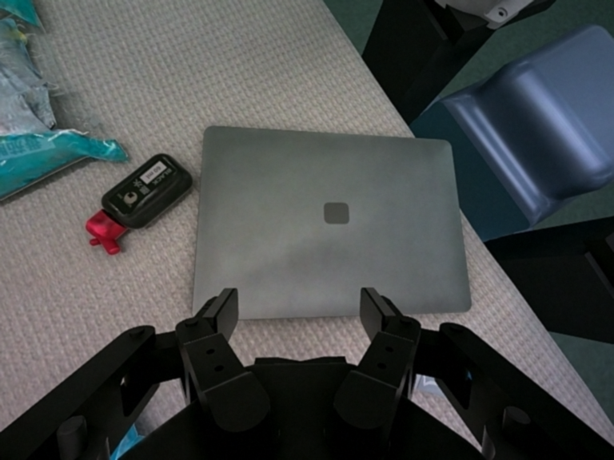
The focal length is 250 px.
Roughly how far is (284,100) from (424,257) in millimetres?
257

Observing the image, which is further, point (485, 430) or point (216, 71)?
point (216, 71)

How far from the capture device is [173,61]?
304 millimetres

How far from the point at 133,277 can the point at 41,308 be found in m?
0.084

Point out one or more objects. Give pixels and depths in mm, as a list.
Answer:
- black bottle (142, 184): 245 mm
- gray laptop (298, 235): 268 mm

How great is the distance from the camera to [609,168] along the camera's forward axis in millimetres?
324

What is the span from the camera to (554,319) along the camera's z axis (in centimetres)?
41.1

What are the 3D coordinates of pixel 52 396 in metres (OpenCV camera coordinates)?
(-0.068, 0.044, 0.066)

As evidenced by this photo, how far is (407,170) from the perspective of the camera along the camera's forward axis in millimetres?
300

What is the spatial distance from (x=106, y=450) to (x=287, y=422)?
4.6cm

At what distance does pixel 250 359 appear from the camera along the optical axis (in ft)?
0.834

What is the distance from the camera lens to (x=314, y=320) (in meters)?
0.269

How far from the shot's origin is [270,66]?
320 millimetres

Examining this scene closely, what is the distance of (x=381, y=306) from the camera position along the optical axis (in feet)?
0.399

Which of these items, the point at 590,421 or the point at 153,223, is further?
the point at 590,421

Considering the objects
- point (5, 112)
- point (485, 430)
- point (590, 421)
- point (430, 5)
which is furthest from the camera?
point (430, 5)

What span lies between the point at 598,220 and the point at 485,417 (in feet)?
1.791

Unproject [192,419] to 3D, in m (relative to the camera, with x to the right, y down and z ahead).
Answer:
(-0.028, 0.047, 0.061)
